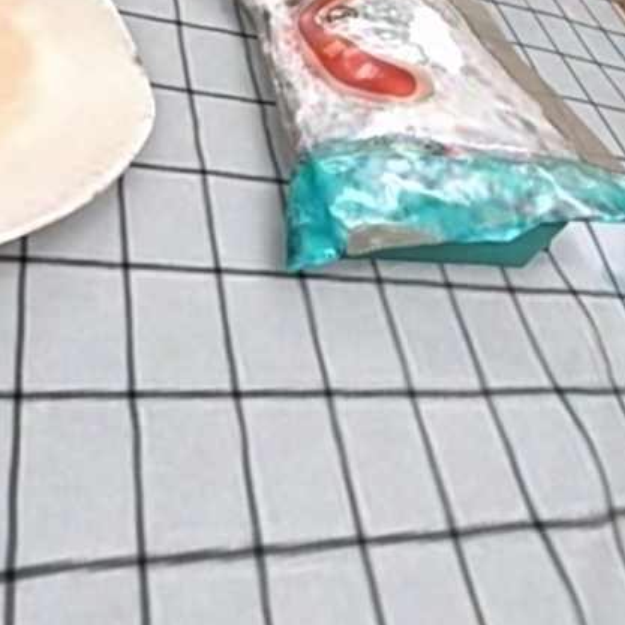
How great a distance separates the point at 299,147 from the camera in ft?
0.840

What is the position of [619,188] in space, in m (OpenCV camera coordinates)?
(0.131, -0.061, 0.300)

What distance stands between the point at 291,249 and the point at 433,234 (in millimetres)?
61

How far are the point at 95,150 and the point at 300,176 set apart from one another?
8.9cm

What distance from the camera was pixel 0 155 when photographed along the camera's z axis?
193mm

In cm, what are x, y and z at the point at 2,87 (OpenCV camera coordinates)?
(-12.5, -9.0, 20.5)

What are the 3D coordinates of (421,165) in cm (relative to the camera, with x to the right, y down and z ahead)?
(4.4, -6.4, 25.8)

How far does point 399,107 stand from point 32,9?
171 mm

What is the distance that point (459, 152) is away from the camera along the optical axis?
0.267m

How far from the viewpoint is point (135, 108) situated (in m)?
0.229

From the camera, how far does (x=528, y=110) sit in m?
0.289

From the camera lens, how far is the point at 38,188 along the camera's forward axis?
0.603 ft

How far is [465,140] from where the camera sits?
0.268 meters

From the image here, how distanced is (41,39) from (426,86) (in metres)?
0.172

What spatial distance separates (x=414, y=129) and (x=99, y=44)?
0.146 meters

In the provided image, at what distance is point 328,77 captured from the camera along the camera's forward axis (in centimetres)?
25.8

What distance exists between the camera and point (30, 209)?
17.5 cm
